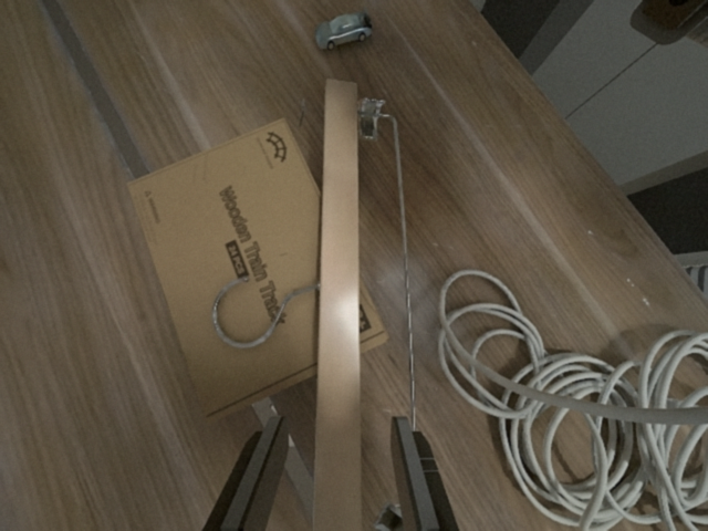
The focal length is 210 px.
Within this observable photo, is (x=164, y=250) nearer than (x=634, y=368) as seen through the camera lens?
Yes

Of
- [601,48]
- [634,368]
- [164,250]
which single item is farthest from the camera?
[601,48]

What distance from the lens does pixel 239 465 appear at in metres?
0.078

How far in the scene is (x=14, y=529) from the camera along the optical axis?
0.196 meters

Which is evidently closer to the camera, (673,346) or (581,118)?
(673,346)

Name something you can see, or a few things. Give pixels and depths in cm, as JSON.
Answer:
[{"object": "toy car", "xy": [346, 28], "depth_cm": 25.0}, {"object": "wooden bar", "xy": [341, 181], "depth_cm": 15.9}, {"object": "white cable", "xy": [616, 413], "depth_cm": 8.2}]

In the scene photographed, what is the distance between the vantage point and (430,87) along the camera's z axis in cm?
25.7

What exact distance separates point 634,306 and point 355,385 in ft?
1.047

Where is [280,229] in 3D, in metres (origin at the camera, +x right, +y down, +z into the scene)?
(-0.059, -0.029, 0.165)

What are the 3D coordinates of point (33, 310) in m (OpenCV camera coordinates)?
(-0.345, 0.048, 0.222)

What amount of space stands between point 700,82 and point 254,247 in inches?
50.86

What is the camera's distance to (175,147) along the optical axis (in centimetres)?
24.6

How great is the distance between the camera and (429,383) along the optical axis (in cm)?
21.4

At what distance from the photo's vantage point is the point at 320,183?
24.1 centimetres

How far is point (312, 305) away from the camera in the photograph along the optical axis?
0.158m

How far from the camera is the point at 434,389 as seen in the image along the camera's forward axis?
21.3cm

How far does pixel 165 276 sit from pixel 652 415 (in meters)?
0.274

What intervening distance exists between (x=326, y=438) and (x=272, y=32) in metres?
0.439
